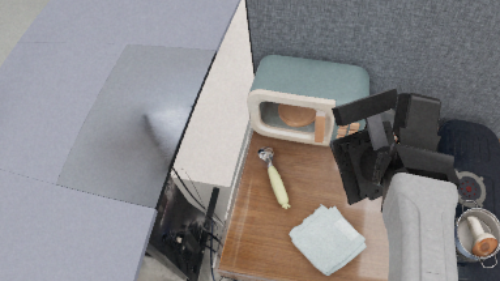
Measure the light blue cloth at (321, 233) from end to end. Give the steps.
Real size ≈ 11.8 cm
Endpoints: (306, 217), (348, 262)
Apparent size = sqrt((348 - 306)^2 + (262 - 217)^2) = 62 px
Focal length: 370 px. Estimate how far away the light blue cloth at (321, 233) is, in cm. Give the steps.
Depth = focal length * real size / apparent size = 370 * 11.8 / 62 = 70.4 cm
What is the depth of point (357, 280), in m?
0.670
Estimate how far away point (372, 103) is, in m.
0.487
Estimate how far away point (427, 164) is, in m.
0.359
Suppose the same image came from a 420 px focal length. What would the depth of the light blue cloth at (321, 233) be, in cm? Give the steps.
Depth = focal length * real size / apparent size = 420 * 11.8 / 62 = 79.9 cm
